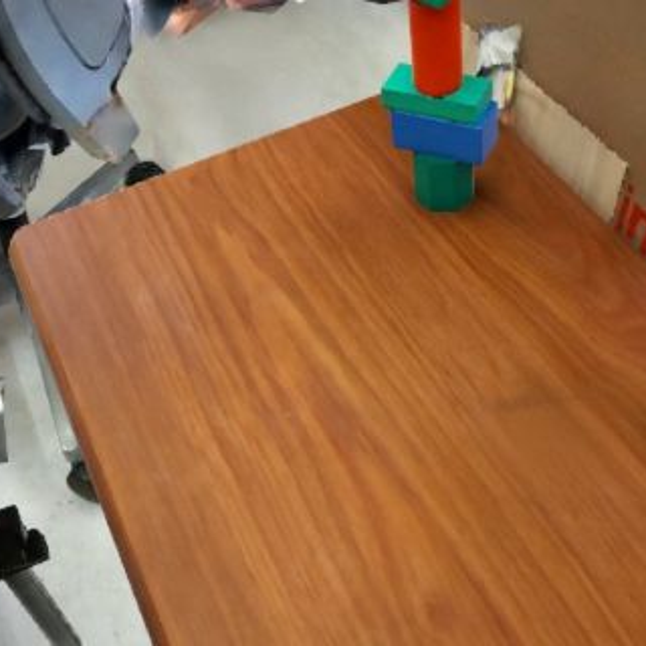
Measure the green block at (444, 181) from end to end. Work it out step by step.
Real span ≈ 3.8 cm
Edge pixels: (414, 181), (474, 181)
Apparent span = 474 - 414 = 60 px
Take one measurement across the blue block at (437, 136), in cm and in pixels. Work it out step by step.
Real span ≈ 6.5 cm
Edge pixels: (393, 140), (498, 132)
Apparent span = √((498 - 393)² + (140 - 132)²) = 105 px
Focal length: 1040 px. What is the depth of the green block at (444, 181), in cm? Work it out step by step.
Distance = focal length × real span / apparent span = 1040 × 3.8 / 60 = 65.9 cm
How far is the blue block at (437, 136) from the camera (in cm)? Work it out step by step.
Distance = focal length × real span / apparent span = 1040 × 6.5 / 105 = 64.4 cm
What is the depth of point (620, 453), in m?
0.534
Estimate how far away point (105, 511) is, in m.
0.551
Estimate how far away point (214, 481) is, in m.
0.547
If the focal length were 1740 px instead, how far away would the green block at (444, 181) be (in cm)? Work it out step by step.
Distance = focal length × real span / apparent span = 1740 × 3.8 / 60 = 110.2 cm
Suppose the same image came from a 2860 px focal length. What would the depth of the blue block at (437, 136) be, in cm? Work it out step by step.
Distance = focal length × real span / apparent span = 2860 × 6.5 / 105 = 177.0 cm
